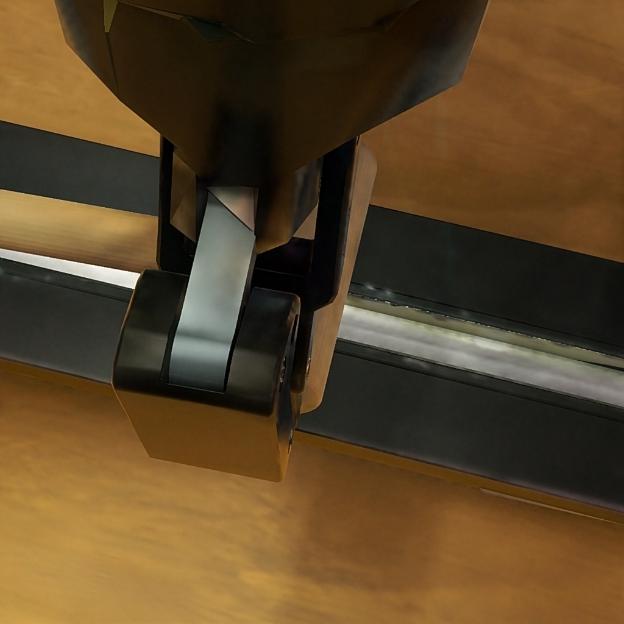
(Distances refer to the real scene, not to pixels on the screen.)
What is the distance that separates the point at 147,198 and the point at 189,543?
0.323 feet

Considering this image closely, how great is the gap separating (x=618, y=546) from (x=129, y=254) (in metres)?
0.168

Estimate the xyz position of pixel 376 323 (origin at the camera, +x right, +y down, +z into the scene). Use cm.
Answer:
(1.7, 0.3, 41.2)

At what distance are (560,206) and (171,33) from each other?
0.278 meters

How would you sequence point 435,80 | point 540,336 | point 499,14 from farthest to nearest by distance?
point 499,14
point 540,336
point 435,80

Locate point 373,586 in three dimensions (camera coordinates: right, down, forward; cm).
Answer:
(1.7, 7.7, 43.1)

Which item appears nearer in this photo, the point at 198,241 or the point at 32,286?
the point at 198,241

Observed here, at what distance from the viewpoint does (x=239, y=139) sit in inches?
9.21

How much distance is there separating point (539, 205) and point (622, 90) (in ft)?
0.164

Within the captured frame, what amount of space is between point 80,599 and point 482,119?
193mm

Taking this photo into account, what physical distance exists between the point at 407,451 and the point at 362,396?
1.8cm

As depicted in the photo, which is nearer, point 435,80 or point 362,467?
point 435,80

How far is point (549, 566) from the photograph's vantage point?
432mm

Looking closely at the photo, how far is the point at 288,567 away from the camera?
1.422 ft

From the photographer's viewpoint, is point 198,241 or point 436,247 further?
point 436,247

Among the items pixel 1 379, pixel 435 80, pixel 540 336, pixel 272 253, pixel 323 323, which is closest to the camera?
pixel 435 80

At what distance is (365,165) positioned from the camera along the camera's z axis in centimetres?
36.3

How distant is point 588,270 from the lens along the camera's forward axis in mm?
408

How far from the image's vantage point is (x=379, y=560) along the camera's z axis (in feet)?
1.423

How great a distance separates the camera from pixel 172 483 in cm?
44.4

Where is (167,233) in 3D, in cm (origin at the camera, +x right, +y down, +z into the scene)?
(-2.7, -1.5, 28.7)

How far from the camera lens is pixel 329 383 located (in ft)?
1.297

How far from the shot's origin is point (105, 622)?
1.405 feet
